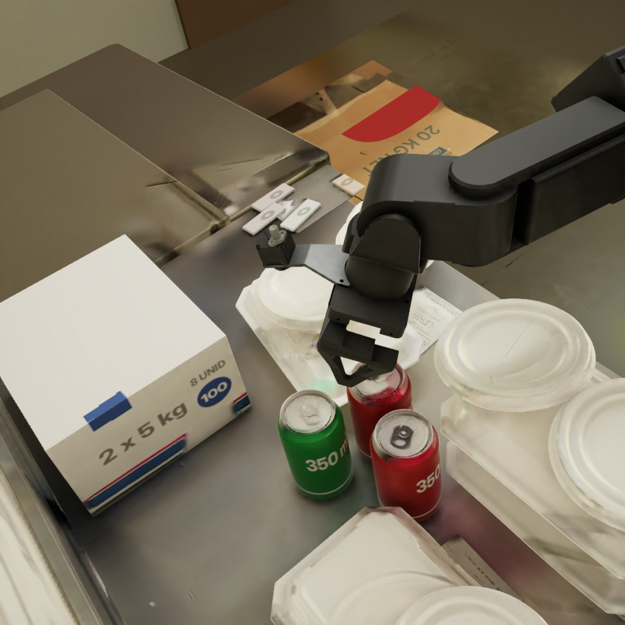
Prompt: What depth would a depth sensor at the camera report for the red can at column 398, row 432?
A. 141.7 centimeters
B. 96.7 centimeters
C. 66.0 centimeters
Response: C.

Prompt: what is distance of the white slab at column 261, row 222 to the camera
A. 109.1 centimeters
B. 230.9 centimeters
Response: A.

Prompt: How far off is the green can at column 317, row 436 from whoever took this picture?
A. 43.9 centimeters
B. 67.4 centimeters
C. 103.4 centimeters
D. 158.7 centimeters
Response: B.

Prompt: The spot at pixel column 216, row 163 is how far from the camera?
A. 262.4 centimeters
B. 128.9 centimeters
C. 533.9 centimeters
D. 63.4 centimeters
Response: B.

